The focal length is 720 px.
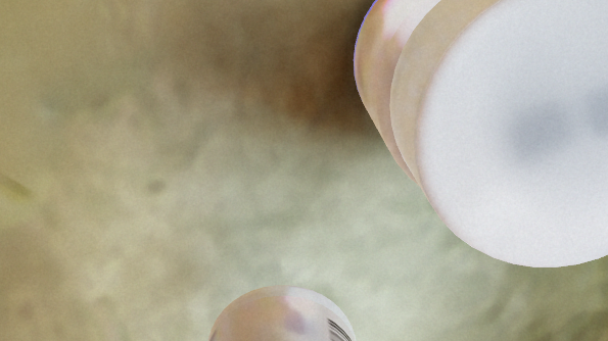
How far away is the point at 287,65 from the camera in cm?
14.1

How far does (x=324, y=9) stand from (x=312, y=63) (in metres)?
0.01

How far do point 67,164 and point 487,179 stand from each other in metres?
0.09

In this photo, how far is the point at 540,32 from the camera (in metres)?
0.08

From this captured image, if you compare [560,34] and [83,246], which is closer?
[560,34]

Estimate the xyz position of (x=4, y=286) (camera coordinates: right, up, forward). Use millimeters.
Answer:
(-65, -25, 153)

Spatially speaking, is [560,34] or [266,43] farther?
[266,43]

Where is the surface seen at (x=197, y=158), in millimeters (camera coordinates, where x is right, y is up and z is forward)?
(-22, 2, 146)

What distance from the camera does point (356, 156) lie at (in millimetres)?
147

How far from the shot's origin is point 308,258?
0.15 m

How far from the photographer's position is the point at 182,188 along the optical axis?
14.8cm

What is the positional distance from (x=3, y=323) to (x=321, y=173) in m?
0.08

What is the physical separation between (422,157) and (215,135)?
0.227 ft

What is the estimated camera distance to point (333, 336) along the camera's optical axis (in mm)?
109

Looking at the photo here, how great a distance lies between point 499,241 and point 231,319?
4.7cm

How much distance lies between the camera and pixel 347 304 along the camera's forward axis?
0.16m

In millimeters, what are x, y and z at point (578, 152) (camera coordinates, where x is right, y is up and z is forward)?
(32, 2, 84)

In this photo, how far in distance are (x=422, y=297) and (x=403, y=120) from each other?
0.08 meters

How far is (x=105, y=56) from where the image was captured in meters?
0.14

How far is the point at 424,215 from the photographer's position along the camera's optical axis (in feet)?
0.50
